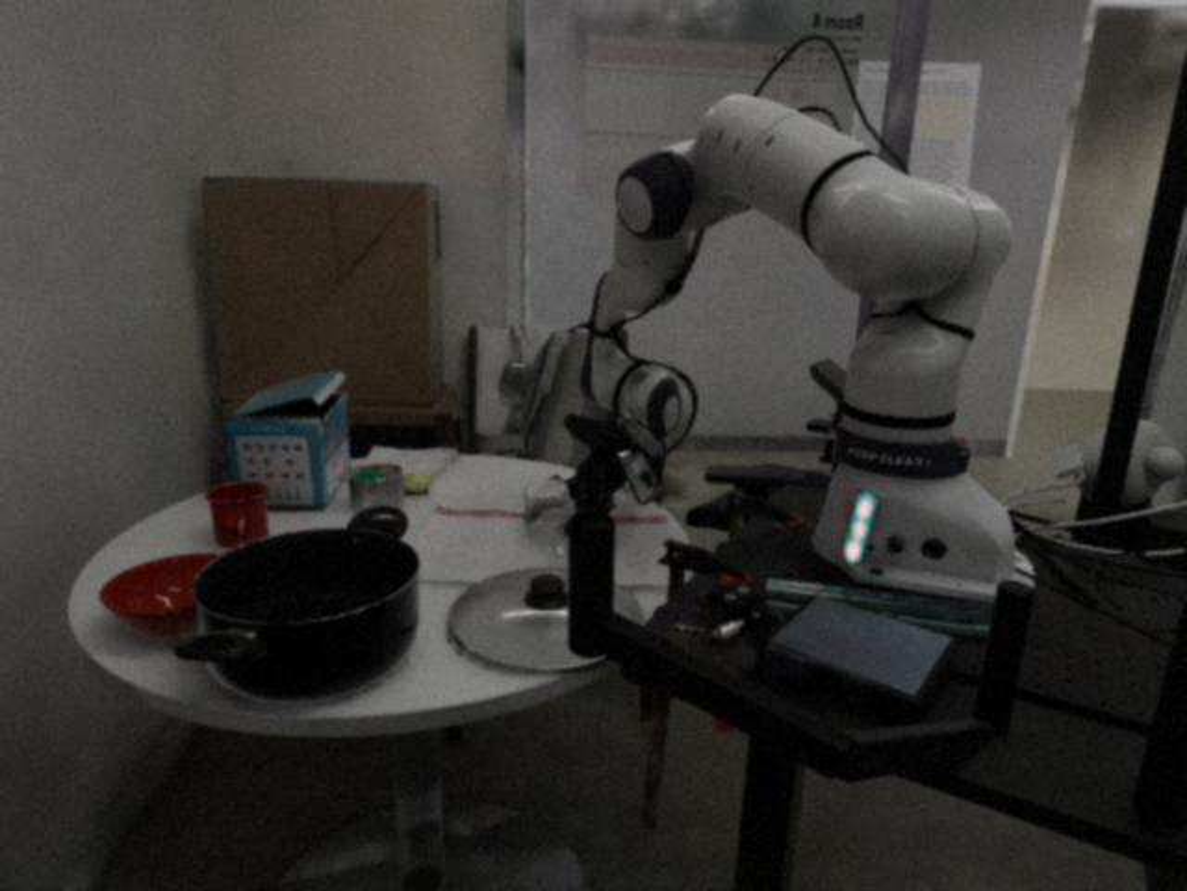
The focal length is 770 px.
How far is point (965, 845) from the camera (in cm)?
162.0
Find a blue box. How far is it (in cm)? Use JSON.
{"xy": [293, 416], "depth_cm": 129.9}
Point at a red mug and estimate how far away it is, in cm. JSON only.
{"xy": [236, 526], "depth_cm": 116.5}
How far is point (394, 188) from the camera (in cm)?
180.8
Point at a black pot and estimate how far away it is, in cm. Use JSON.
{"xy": [221, 589], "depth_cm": 91.2}
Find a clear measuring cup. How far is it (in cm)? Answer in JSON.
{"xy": [555, 509], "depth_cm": 117.3}
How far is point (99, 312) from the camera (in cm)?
150.0
